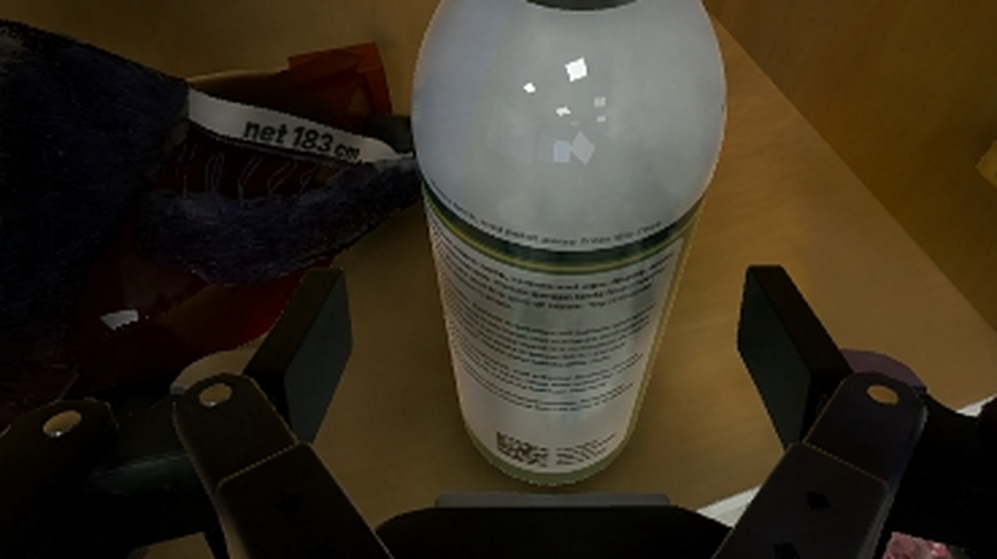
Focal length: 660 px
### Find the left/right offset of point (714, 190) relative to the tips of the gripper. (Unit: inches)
I'd say 3.2 inches to the right.

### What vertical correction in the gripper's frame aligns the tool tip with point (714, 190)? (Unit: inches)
It's 1.6 inches down in the gripper's frame.

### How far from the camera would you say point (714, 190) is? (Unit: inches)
Maybe 12.3 inches.

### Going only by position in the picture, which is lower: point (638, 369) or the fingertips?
In the picture, point (638, 369) appears lower than the fingertips.

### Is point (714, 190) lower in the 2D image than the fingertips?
No.

